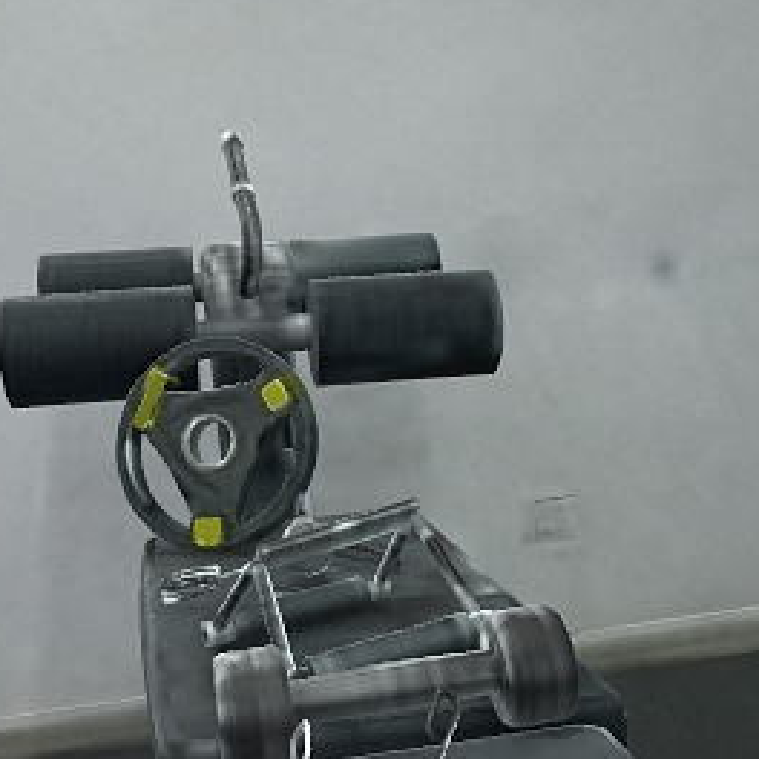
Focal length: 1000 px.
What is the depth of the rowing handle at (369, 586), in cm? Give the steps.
Physical size ~ 20.1 cm
Edges: (219, 611), (456, 572)
Size in pixels = sqrt((456 - 219)**2 + (611 - 572)**2) = 240 px
Distance = focal length * physical size / size in pixels = 1000 * 20.1 / 240 = 83.8 cm
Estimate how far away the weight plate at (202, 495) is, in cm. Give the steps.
Physical size ~ 25.6 cm
Edges: (217, 336), (217, 552)
Size in pixels = 552 - 336 = 216 px
Distance = focal length * physical size / size in pixels = 1000 * 25.6 / 216 = 118.5 cm
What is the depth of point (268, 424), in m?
1.167
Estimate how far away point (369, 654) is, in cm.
74.5
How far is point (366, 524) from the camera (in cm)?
82.2
